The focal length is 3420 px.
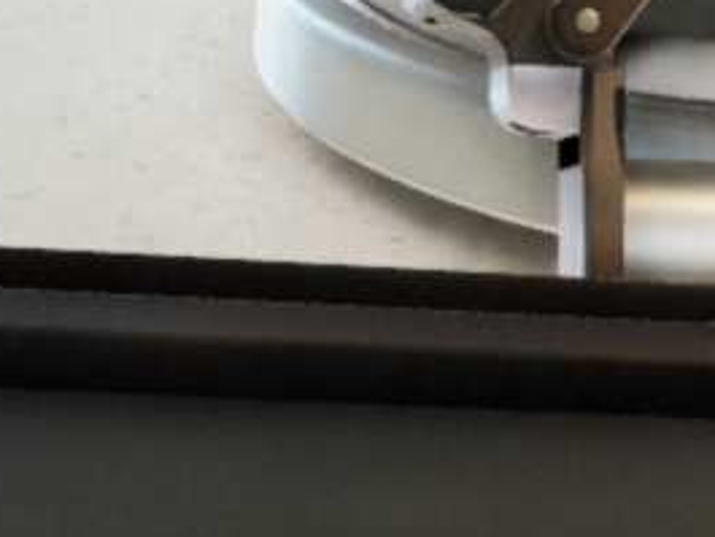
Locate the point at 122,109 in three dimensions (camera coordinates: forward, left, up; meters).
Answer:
(0.645, 0.044, 0.030)

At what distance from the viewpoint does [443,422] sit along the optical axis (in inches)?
20.45

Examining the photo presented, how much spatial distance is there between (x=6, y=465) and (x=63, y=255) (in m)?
0.042

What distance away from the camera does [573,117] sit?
1.840ft

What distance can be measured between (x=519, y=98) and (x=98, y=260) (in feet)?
0.259

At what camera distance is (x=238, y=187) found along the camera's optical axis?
621 mm

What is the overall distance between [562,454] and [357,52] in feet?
0.402

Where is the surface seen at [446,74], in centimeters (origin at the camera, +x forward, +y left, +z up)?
(60.2, -1.6, 3.4)

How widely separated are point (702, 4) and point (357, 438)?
0.136 m

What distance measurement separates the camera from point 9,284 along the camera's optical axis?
52.5 centimetres

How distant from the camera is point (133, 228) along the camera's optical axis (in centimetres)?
60.3

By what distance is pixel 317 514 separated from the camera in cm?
49.2

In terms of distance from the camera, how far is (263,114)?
0.649 meters

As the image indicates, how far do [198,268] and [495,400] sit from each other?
0.050 metres

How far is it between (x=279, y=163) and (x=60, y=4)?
0.078 metres

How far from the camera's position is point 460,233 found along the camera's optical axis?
2.011ft

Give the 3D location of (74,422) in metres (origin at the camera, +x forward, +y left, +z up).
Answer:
(0.509, 0.042, -0.023)

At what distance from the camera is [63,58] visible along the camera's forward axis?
26.11 inches

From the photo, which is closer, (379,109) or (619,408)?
(619,408)
